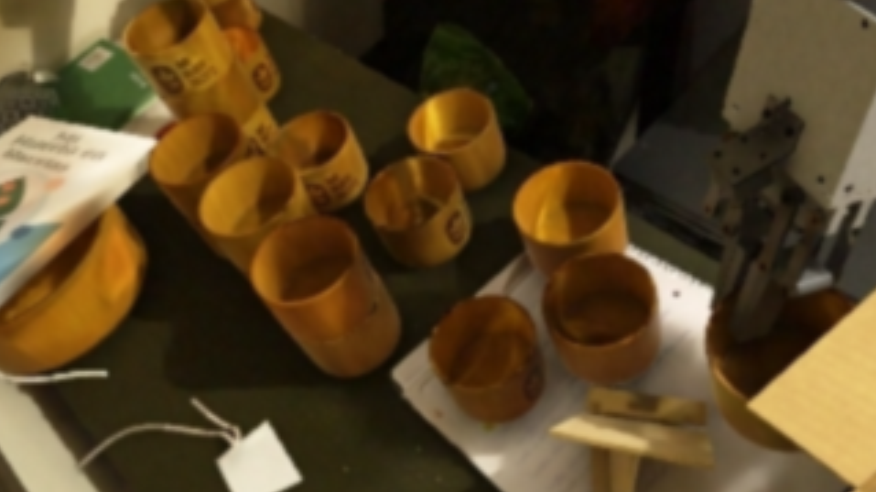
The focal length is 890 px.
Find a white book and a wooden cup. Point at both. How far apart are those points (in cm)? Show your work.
White book: pixel (34, 210), depth ≈ 79.3 cm
Wooden cup: pixel (470, 155), depth ≈ 79.9 cm
Gap across the image ≈ 39.4 cm
Depth gap = 79.9 − 79.3 = 0.6 cm
Total distance = √(gap across the image² + depth gap²) = √(39.4² + 0.6²) = 39.4 cm
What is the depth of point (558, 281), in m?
0.677
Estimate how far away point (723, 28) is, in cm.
158.9
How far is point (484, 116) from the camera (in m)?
0.849
